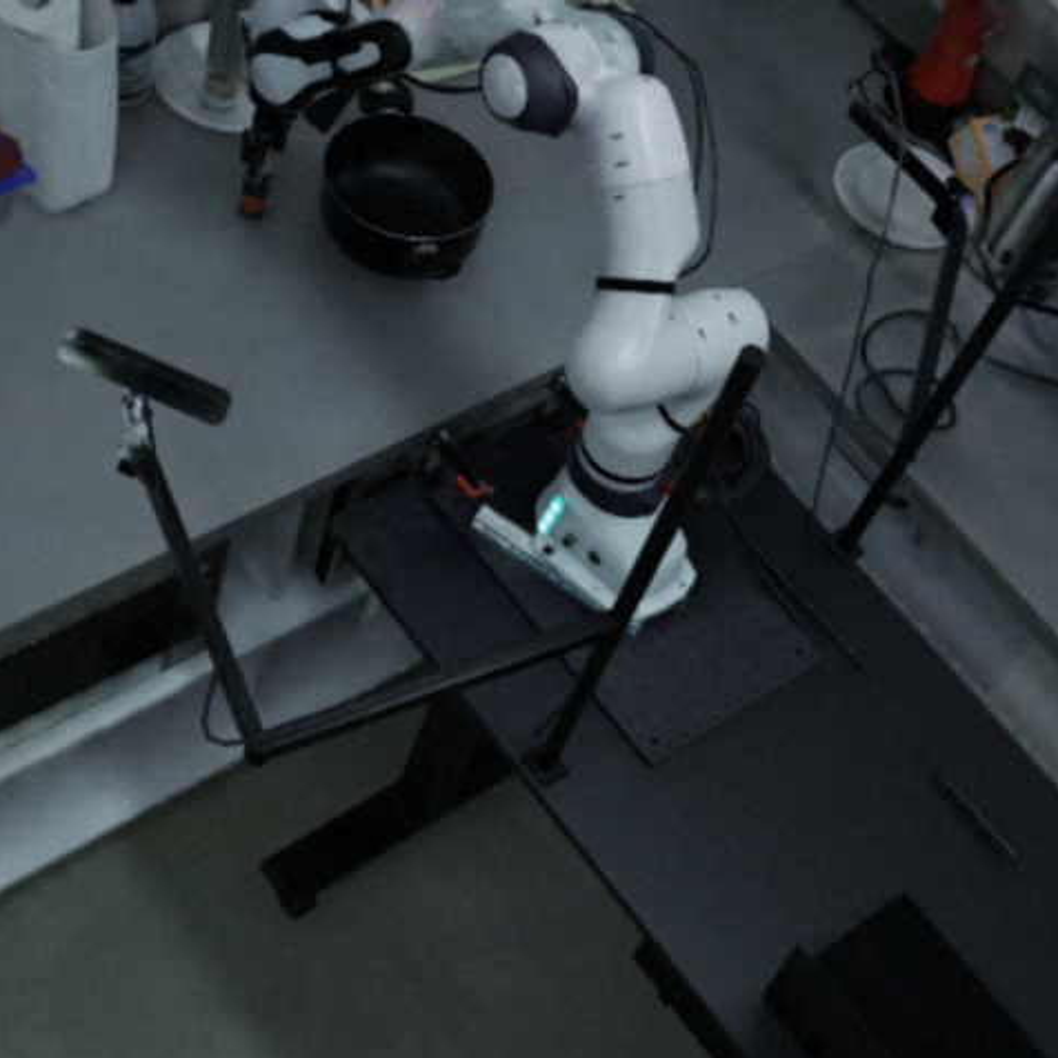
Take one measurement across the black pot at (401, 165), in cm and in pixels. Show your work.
Physical size ≈ 25.7 cm
Edge pixels: (326, 142), (482, 233)
Size in pixels = √((482 - 326)² + (233 - 142)²) = 181 px
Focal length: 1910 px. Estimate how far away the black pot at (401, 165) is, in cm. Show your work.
Depth = focal length × physical size / size in pixels = 1910 × 25.7 / 181 = 271.2 cm
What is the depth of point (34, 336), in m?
2.491
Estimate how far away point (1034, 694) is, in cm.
276.3
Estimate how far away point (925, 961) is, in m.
2.245
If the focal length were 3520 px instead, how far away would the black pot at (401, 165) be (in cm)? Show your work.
Depth = focal length × physical size / size in pixels = 3520 × 25.7 / 181 = 499.8 cm
